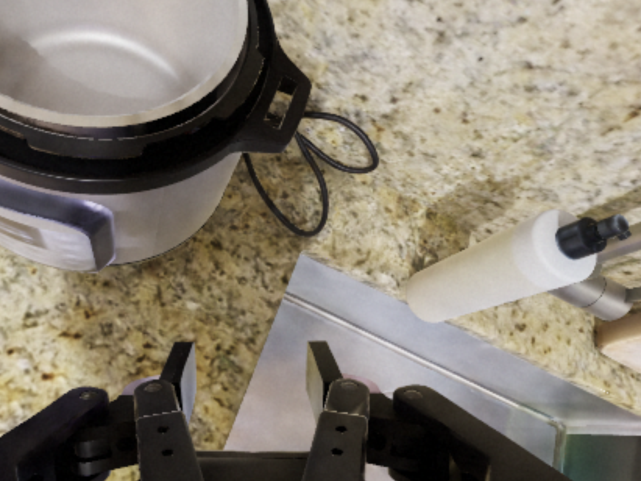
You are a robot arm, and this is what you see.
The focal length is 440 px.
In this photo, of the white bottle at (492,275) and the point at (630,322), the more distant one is the point at (630,322).
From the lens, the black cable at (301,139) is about 516 millimetres away.
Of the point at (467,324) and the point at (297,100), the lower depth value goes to the point at (297,100).
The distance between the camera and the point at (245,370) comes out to 412 millimetres.
